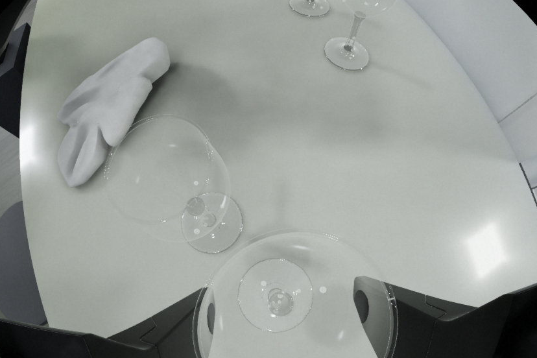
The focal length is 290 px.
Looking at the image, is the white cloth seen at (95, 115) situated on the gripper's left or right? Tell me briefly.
Hmm, left.
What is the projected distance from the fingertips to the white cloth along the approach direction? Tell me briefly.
About 0.169 metres, forward only.
